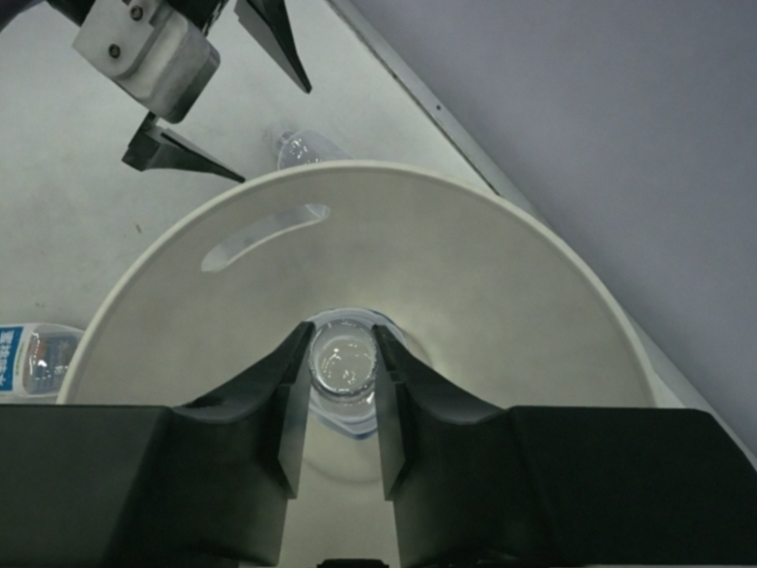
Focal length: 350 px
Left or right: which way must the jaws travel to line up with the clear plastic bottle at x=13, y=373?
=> left
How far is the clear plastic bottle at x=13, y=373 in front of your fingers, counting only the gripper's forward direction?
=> approximately 5.3 cm
